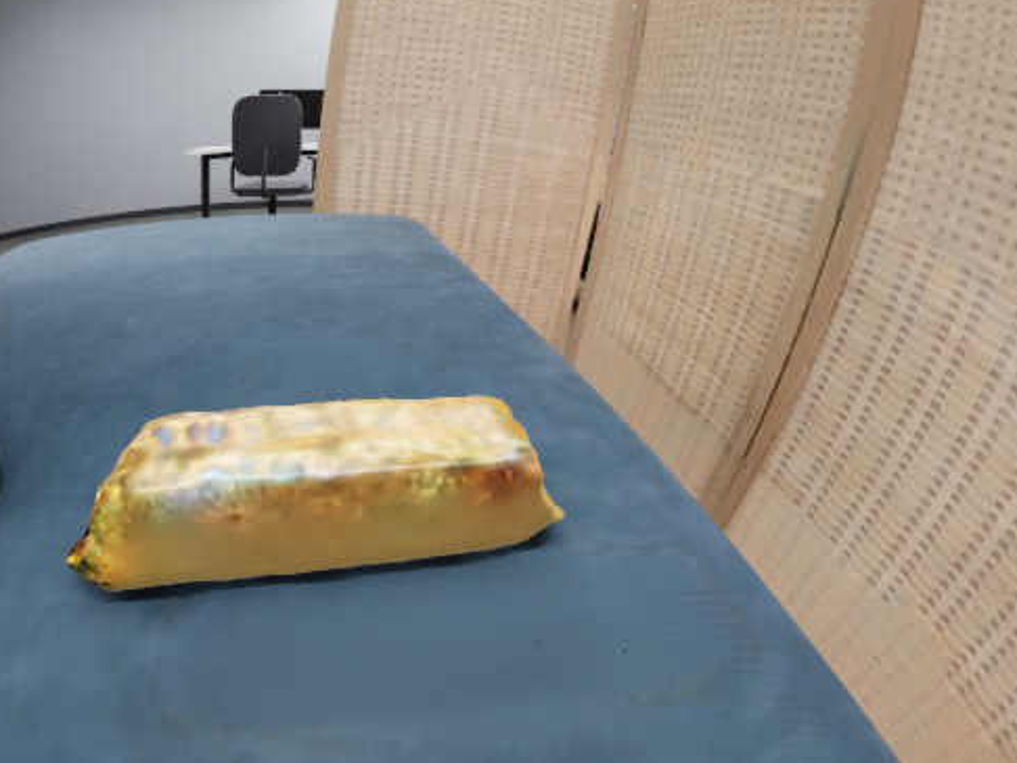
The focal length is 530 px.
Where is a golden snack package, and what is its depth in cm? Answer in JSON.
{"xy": [383, 475], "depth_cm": 17.1}
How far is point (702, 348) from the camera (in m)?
0.65
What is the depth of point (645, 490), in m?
0.26
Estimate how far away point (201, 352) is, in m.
0.33
